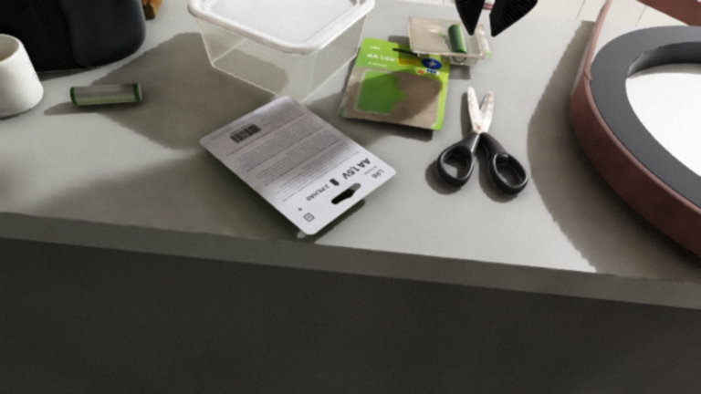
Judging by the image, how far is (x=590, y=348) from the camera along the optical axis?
39.5 centimetres

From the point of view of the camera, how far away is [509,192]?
0.353 m

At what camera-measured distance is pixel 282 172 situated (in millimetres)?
332

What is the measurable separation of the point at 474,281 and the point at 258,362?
0.233m

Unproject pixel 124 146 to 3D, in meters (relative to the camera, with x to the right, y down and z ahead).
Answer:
(-0.165, -0.037, 0.360)

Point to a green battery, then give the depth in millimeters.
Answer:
[454, 32], 479 millimeters

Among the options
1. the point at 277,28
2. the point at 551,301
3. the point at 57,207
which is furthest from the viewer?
the point at 277,28

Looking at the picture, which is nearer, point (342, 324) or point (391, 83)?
point (342, 324)

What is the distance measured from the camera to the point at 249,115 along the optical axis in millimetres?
369

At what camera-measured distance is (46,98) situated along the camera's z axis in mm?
389

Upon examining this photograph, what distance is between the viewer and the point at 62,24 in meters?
0.385

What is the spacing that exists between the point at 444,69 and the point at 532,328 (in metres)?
0.237

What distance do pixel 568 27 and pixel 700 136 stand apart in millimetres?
198

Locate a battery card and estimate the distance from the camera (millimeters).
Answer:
(383, 71), 440 millimeters

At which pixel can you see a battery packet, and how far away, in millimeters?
(317,159), 343 millimeters

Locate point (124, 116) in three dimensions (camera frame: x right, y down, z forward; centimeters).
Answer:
(-17.5, -6.2, 38.2)

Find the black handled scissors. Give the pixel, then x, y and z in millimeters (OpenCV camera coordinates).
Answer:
[483,118], at (110, -66, 410)

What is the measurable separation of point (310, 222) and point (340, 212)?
0.81 inches

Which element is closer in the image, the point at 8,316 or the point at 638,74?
the point at 8,316

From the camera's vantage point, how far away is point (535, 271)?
1.045ft

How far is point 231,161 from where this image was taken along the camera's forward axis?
33.5 cm
